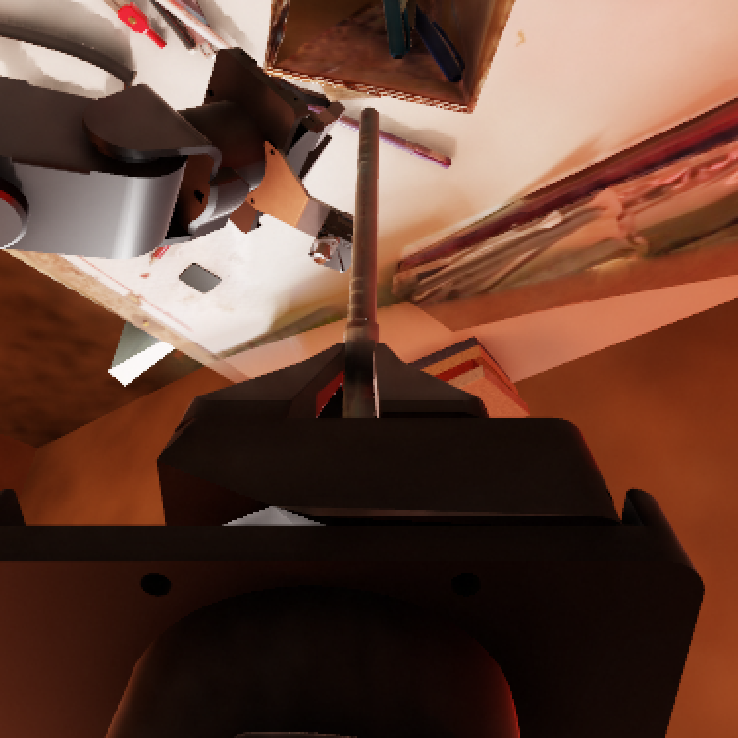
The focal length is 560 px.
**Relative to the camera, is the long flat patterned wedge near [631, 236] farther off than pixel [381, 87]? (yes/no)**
Yes

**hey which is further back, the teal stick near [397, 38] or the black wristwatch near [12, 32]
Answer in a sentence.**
The more distant is the black wristwatch.

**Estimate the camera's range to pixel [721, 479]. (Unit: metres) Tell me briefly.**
Roughly 0.982 meters.

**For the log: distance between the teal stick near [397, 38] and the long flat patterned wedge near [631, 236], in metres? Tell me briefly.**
About 0.360 meters, straight-line.

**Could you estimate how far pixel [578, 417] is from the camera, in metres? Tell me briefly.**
About 1.168 meters from the camera.

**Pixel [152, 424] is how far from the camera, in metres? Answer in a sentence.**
Pixel [152, 424] sits about 2.000 meters away.

